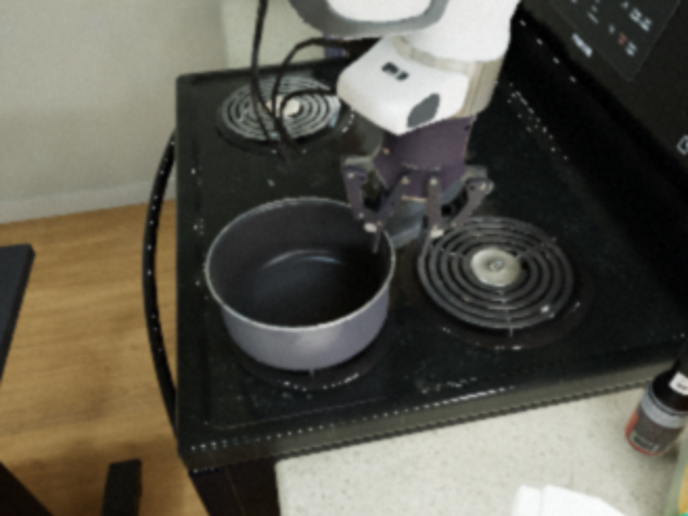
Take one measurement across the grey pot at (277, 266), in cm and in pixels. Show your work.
Actual span: about 18.1 cm
Edge pixels: (207, 281), (388, 285)
Span in the image = sqrt((388 - 207)^2 + (285 - 281)^2) = 181 px
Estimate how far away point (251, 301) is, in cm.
70.2
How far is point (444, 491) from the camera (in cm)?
61.3
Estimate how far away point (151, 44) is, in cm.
187.3
